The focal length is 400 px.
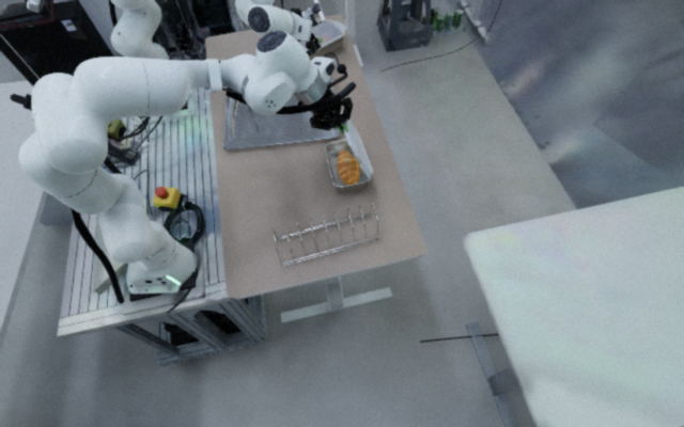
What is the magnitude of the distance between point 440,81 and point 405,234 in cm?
187.1

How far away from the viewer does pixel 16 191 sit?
52.76 inches

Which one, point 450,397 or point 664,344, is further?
point 450,397

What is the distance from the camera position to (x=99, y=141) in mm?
730

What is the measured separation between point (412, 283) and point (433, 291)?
0.111 metres

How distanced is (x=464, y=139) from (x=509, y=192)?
1.456 ft

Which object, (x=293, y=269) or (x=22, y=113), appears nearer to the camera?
(x=293, y=269)

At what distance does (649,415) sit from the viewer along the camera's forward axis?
95.0 cm

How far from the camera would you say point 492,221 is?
85.63 inches

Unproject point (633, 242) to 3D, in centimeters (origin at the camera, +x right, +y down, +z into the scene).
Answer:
(85.1, 8.6, 117.2)

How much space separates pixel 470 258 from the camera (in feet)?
3.835

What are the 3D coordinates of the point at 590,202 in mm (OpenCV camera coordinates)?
(1370, -62, 2211)

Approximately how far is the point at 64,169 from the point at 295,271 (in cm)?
63.2

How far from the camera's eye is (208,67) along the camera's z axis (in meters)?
0.901

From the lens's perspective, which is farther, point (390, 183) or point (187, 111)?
point (187, 111)

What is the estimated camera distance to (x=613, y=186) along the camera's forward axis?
225.8cm

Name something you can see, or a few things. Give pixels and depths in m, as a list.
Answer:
- emergency stop button (168, 200): 1.419 m

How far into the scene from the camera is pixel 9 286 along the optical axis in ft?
3.819
